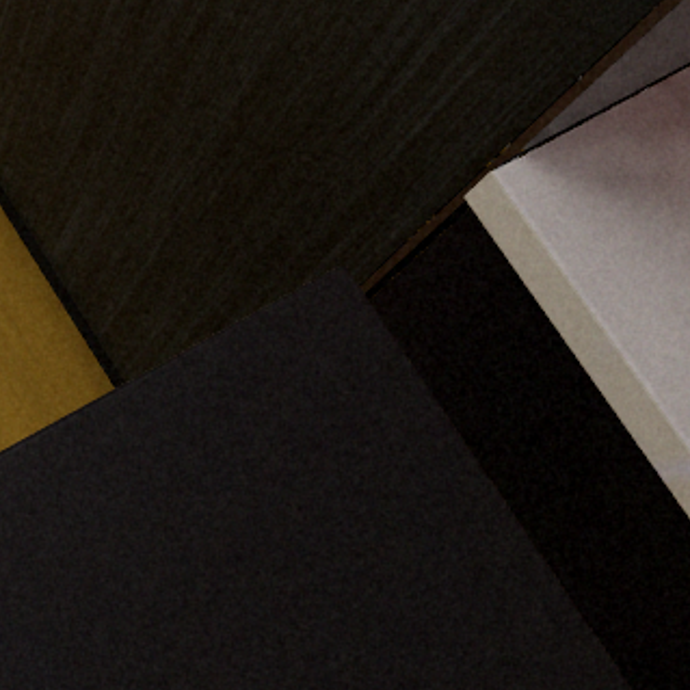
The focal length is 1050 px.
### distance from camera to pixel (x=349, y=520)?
46.4 cm.

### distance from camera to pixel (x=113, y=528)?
42.4 cm.

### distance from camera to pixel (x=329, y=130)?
69.9 cm.

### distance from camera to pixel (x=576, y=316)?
57.5 cm.

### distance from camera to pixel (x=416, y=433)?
49.2 cm.

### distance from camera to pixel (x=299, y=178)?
74.9 cm.

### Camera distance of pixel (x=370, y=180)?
69.1 cm.

